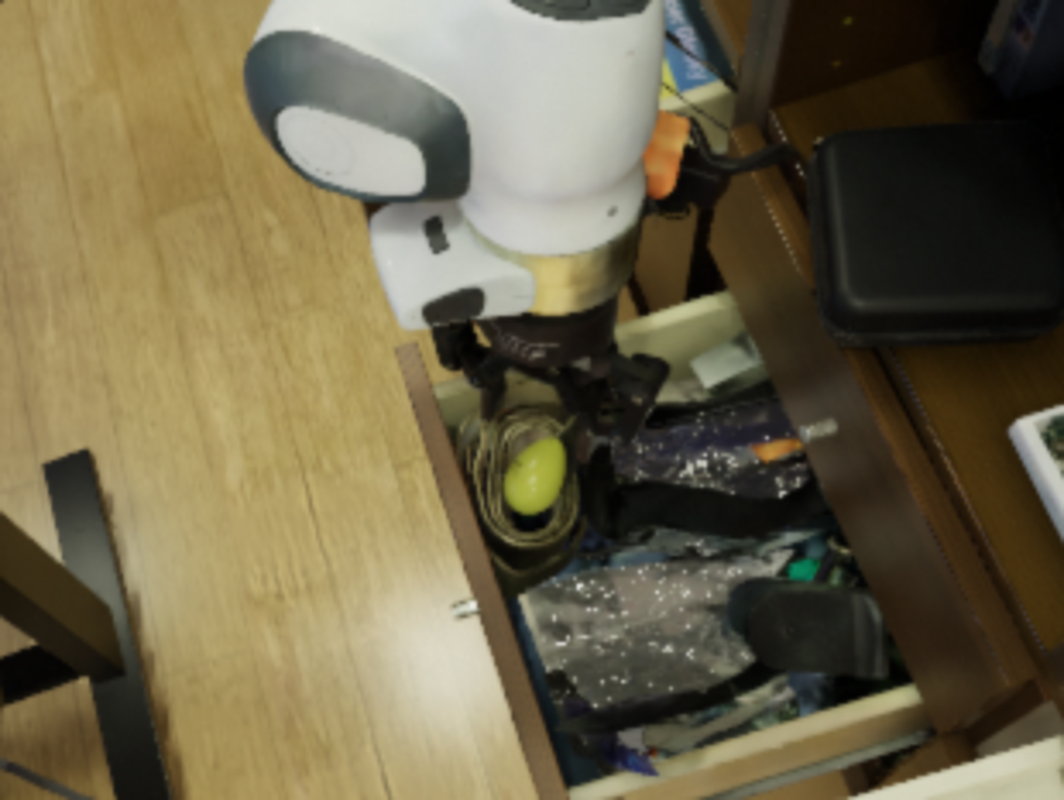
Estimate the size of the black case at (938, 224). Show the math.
Physical size ≈ 11.8 cm
Opposite edges: (932, 123), (946, 346)
Size in pixels = √((946 − 932)² + (346 − 123)²) = 223 px
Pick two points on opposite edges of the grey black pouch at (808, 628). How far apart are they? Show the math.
Physical size ≈ 5.7 cm
Opposite edges: (805, 672), (812, 580)
Size in pixels = √((812 − 805)² + (672 − 580)²) = 92 px
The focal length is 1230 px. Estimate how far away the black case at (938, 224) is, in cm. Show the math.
Depth = focal length × physical size / size in pixels = 1230 × 11.8 / 223 = 65.1 cm
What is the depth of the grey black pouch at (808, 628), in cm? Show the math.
Depth = focal length × physical size / size in pixels = 1230 × 5.7 / 92 = 76.2 cm
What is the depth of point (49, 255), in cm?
209.5
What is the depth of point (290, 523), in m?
1.846
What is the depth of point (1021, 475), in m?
0.600
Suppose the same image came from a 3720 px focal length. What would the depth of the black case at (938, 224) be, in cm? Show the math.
Depth = focal length × physical size / size in pixels = 3720 × 11.8 / 223 = 196.8 cm
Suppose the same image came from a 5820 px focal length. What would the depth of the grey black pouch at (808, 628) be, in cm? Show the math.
Depth = focal length × physical size / size in pixels = 5820 × 5.7 / 92 = 360.6 cm
